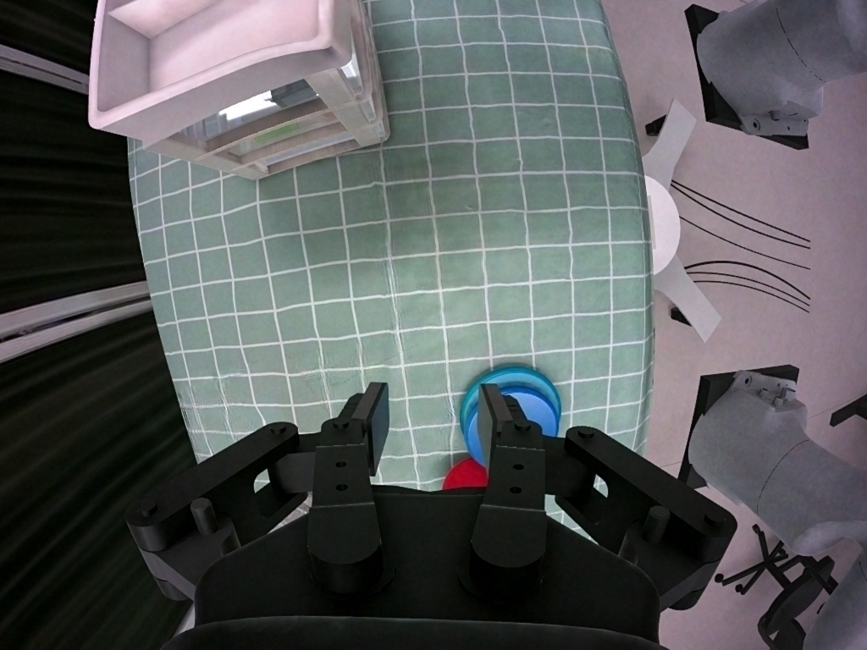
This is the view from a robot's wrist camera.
Aiming the tool tip at the spot at x=304, y=49 without moving forward requires 7 centimeters left and 17 centimeters up.
For alignment with the spot at x=107, y=43, the direction of travel is left.
For the fingertips to be even with the spot at x=304, y=49, the arm must advance 4 centimeters.
Relative to where the gripper currently aims, the spot at x=781, y=447 lies 38 centimeters right and 13 centimeters down.
The forward distance from the fingertips along the approach axis to the spot at x=781, y=447 is 12 centimeters.
In gripper coordinates, the vertical delta from the gripper's pointing axis to the spot at x=107, y=43 is 21 centimeters up.
Looking down the gripper's axis, the fingertips are behind the spot at x=107, y=43 by 2 centimeters.
